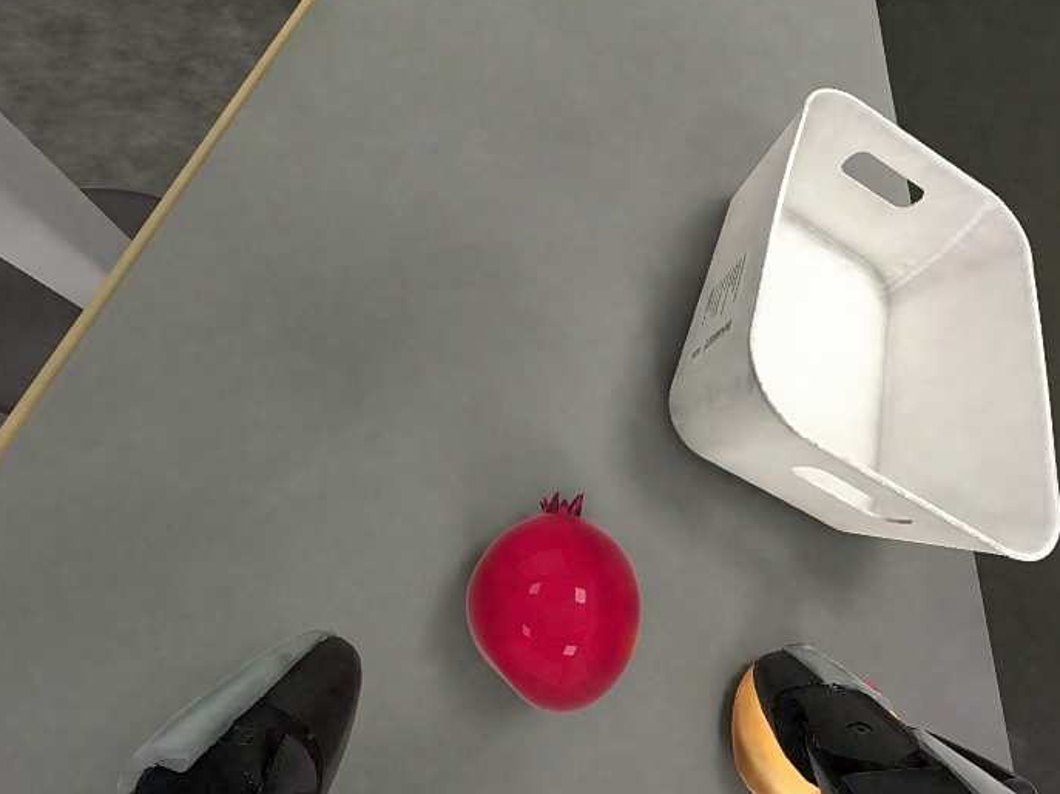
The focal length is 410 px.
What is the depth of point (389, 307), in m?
0.250
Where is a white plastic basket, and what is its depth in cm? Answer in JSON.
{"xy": [917, 418], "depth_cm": 30.6}
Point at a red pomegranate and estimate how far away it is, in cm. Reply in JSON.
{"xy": [551, 640], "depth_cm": 15.3}
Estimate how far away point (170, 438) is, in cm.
19.9
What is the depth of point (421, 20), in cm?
33.0
